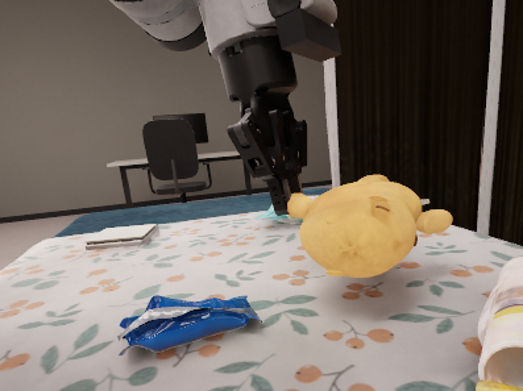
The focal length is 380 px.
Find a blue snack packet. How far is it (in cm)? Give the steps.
Position in the image: (165, 329)
Edges: (118, 334), (247, 297)
Size in the image = √((247 - 118)² + (334 - 297)²) = 134 px
Actual size ≈ 12.2 cm
Distance = focal length × actual size / size in the image = 380 × 12.2 / 134 = 34.6 cm
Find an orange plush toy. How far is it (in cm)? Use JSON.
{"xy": [353, 244], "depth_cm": 29.5}
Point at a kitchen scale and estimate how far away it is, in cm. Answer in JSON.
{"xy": [123, 237], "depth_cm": 65.9}
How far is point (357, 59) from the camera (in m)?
1.202
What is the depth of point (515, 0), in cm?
106.1
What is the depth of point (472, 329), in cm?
31.9
